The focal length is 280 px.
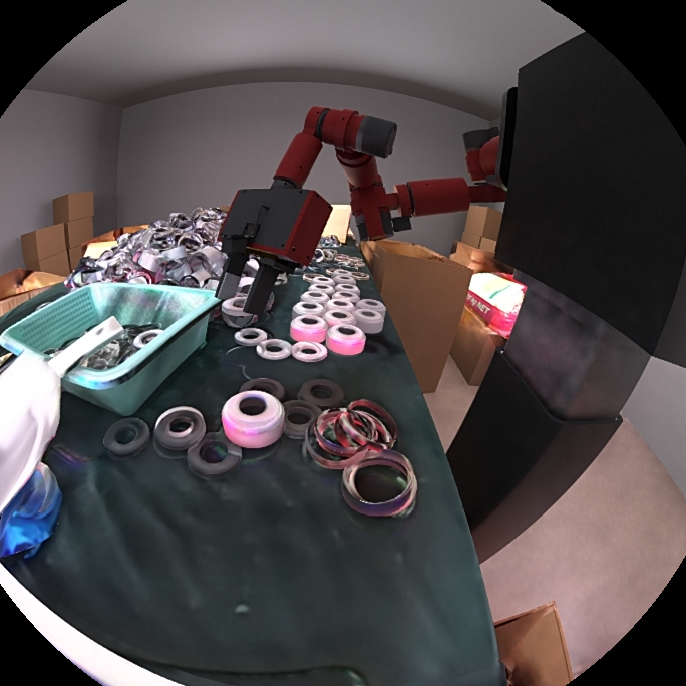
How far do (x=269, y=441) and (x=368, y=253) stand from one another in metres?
1.347

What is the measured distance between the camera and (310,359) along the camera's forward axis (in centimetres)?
43.0

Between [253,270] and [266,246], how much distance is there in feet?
1.491

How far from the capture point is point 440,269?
1.188 m

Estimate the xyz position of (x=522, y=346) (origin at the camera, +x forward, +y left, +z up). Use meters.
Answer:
(0.299, -0.222, -0.003)

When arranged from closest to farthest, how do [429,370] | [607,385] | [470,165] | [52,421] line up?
1. [52,421]
2. [607,385]
3. [470,165]
4. [429,370]

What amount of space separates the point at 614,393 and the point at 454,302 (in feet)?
3.774

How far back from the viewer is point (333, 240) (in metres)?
1.496

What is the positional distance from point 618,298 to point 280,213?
34.7 centimetres

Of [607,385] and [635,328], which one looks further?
[607,385]

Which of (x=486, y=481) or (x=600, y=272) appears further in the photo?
(x=486, y=481)

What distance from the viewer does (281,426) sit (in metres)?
0.279

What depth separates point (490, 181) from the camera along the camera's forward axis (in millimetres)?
424

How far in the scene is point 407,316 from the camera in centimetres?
126.2

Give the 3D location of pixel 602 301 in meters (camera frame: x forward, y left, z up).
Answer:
(0.162, -0.217, 0.037)

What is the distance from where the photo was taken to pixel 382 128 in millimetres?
283

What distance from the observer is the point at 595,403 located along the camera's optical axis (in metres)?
0.213

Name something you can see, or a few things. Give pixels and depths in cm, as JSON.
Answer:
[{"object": "white plastic scoop", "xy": [36, 384], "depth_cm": 17.4}, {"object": "sleeve", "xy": [248, 431], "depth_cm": 25.3}, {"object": "washer", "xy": [236, 459], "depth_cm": 24.5}]
